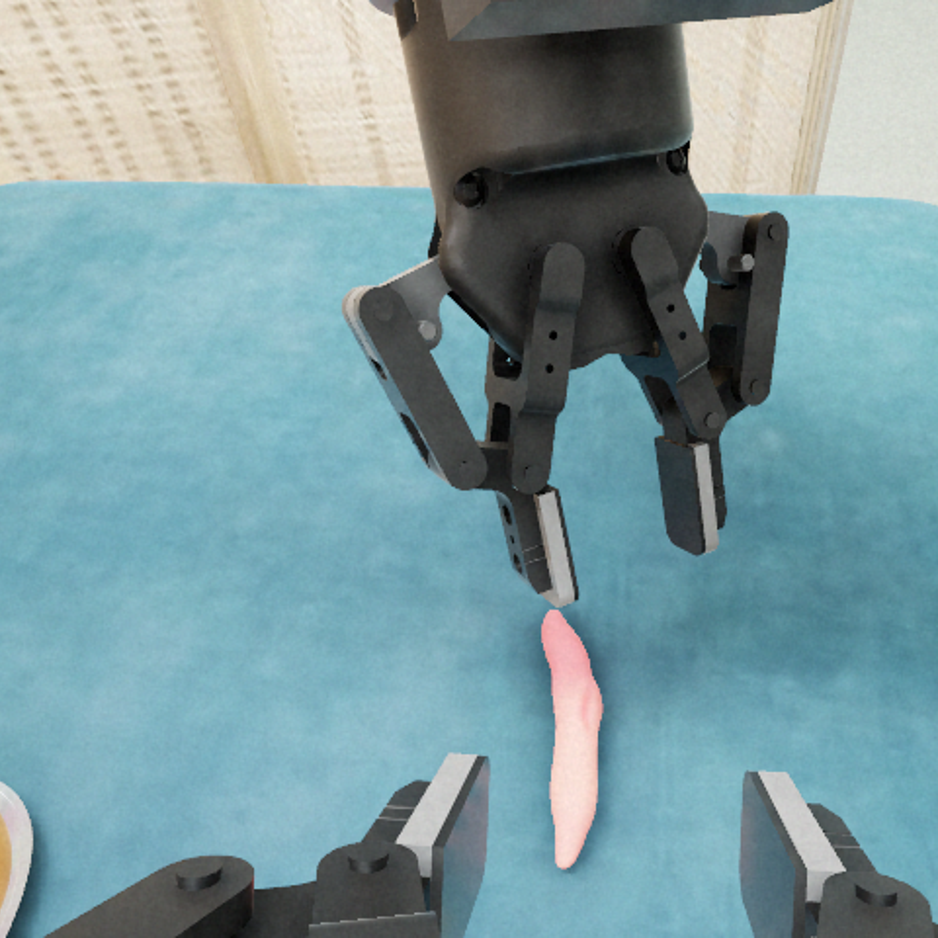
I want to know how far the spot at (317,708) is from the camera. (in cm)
31.8 centimeters, roughly.
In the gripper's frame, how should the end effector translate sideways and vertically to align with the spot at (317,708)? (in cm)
Go 11.4 centimeters left and 3.4 centimeters down.
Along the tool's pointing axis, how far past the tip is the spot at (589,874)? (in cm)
Around 13.6 centimeters to go.
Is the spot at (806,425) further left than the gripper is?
No.
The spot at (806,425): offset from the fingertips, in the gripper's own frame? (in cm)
It's 9.6 centimeters right, 8.0 centimeters up and 27.9 centimeters forward in the gripper's frame.
